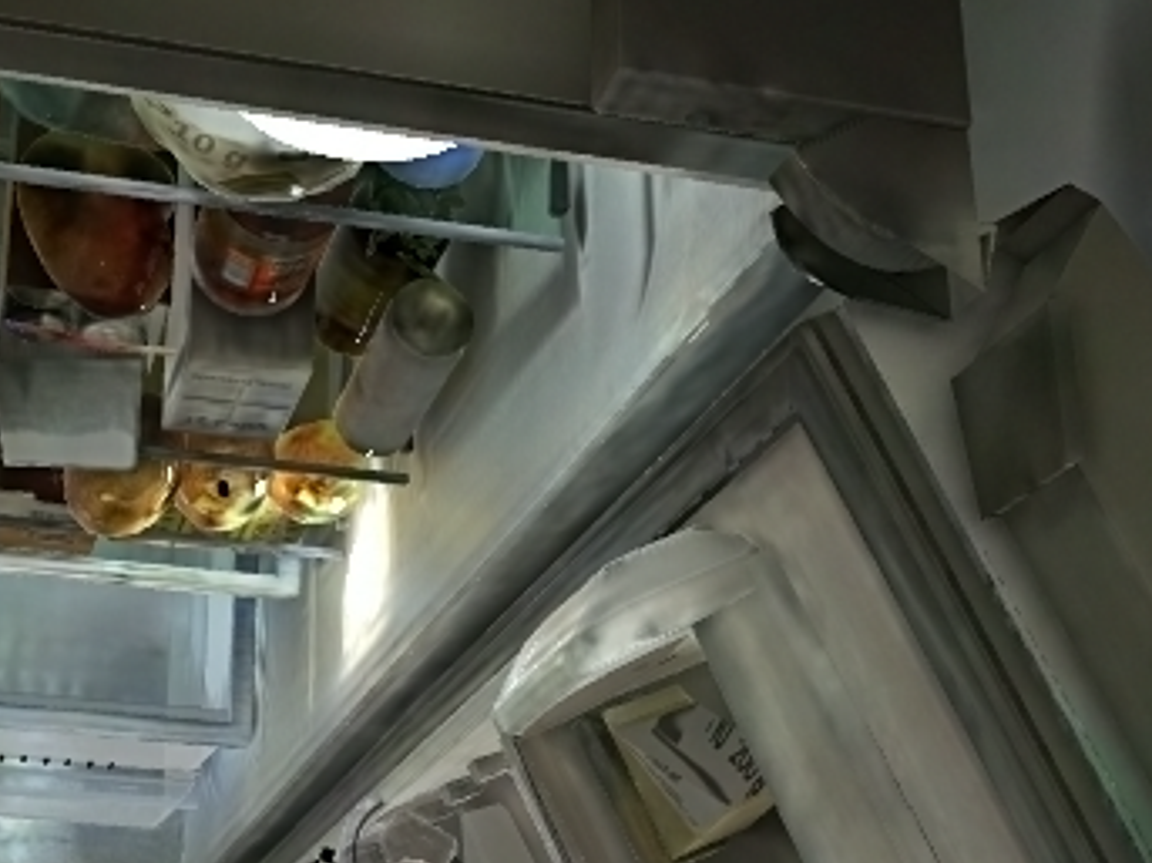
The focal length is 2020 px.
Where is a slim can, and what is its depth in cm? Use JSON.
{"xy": [361, 414], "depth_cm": 134.4}
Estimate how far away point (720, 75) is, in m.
0.75
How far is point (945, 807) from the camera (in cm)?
80.5
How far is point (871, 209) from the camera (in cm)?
75.3
